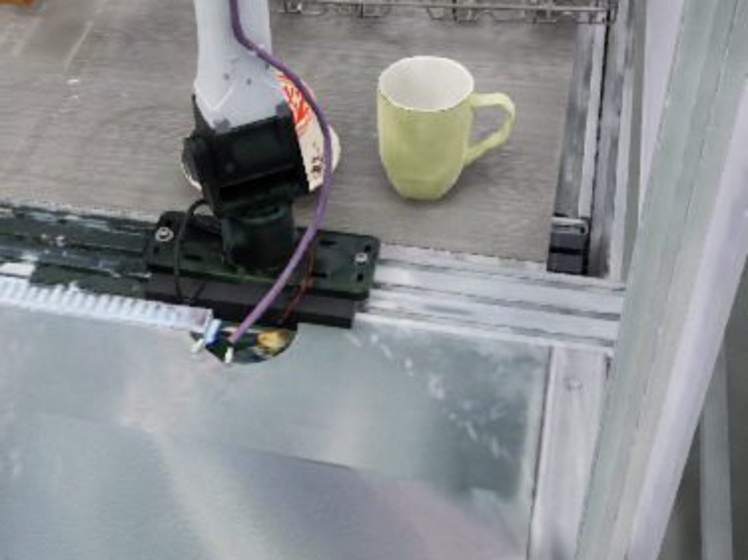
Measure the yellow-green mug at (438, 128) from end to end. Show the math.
Actual size ≈ 11.5 cm
Edges: (386, 68), (469, 163)
Apparent size = sqrt((469 - 386)^2 + (163 - 68)^2) = 126 px
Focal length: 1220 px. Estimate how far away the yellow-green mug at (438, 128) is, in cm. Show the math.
Distance from the camera = focal length * actual size / apparent size = 1220 * 11.5 / 126 = 111.3 cm
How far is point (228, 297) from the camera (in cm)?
103.5
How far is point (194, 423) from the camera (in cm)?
95.7
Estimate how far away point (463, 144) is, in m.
1.088
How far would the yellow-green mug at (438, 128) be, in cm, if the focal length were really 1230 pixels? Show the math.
Distance from the camera = focal length * actual size / apparent size = 1230 * 11.5 / 126 = 112.3 cm
